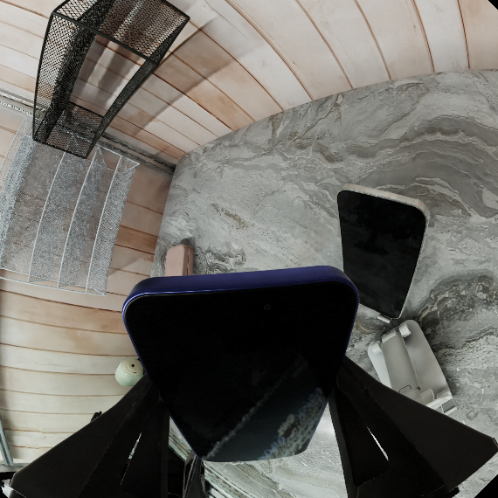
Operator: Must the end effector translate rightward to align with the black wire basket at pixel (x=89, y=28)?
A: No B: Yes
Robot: A
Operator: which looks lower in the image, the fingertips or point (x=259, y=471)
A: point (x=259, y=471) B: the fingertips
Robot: A
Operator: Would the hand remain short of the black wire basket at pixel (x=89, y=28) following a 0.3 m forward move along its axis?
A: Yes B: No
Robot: B
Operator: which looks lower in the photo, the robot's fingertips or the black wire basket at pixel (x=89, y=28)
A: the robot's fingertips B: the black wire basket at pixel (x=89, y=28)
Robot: A
